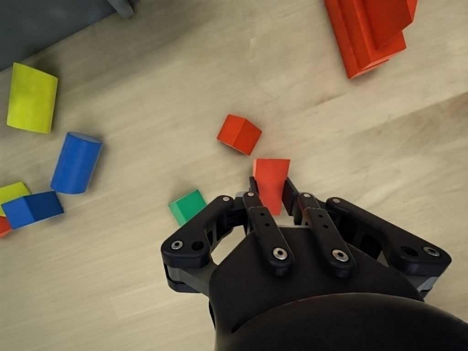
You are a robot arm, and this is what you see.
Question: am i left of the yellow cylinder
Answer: no

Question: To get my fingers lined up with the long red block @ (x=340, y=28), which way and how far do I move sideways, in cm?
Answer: 6.3 centimetres to the right

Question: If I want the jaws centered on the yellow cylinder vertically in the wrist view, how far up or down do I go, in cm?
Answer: 8.8 centimetres up

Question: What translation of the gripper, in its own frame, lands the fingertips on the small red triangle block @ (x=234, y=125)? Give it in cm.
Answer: 3.5 centimetres to the left; 5.6 centimetres up; 1.9 centimetres forward

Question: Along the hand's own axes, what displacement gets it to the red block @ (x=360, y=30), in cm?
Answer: 7.0 centimetres to the right; 13.2 centimetres up; 2.4 centimetres forward

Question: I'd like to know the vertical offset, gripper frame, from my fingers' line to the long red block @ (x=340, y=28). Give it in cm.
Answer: 14.0 centimetres up

